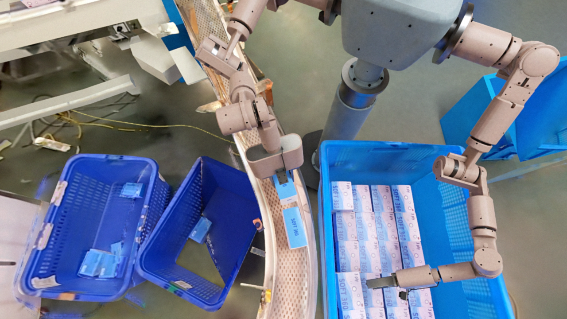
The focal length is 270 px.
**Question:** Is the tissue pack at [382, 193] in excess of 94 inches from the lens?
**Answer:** Nope

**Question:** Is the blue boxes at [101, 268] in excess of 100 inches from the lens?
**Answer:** Nope

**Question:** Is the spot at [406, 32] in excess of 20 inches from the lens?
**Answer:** Yep

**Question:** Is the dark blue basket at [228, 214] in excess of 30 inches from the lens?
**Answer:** Yep

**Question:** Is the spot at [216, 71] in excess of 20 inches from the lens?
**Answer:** Yep

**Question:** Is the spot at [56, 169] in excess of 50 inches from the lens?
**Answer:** Yep

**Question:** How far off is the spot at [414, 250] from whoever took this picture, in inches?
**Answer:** 43.8

